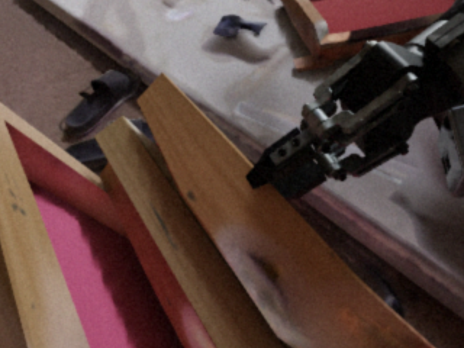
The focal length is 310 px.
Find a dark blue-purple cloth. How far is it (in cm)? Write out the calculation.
Pixel: (235, 22)
Endpoints: (217, 25), (265, 25)
Size in pixels = 265 - 217 = 48 px
True size ≈ 14.8 cm
Distance from the camera = focal length × true size / size in pixels = 310 × 14.8 / 48 = 95.6 cm
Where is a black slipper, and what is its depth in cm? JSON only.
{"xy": [94, 109], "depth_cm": 93.2}
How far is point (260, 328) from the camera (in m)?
0.197
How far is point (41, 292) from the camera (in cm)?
14.0
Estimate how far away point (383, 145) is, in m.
0.223
